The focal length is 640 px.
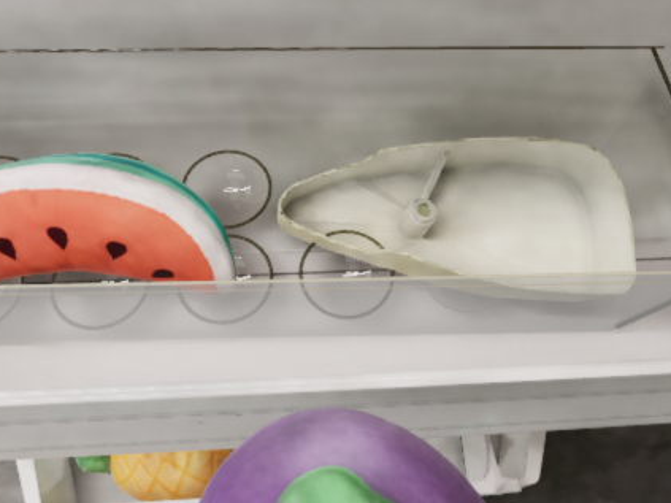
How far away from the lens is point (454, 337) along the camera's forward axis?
0.939 feet

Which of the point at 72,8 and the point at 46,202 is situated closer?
the point at 46,202

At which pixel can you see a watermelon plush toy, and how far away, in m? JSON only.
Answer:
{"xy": [3, 218], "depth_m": 0.233}

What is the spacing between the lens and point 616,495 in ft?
4.648

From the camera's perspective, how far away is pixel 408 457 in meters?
0.115

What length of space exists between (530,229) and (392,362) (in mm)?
86

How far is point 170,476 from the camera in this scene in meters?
0.496

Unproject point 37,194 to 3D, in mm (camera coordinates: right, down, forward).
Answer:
(-108, -21, 229)

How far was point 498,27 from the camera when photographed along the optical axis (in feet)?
0.970

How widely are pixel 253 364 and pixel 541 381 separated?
129 mm

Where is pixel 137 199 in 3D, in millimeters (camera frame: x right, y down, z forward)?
(-73, -20, 232)

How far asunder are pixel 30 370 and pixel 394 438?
0.207 meters

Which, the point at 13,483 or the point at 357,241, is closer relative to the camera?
the point at 357,241

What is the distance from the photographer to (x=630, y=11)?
29.2 cm

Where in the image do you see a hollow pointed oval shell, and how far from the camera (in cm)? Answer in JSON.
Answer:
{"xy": [549, 195], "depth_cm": 29.3}

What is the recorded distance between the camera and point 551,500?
1406 mm

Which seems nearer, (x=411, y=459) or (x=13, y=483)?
(x=411, y=459)

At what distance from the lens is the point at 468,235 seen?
0.934 ft

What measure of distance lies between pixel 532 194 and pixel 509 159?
0.019 m
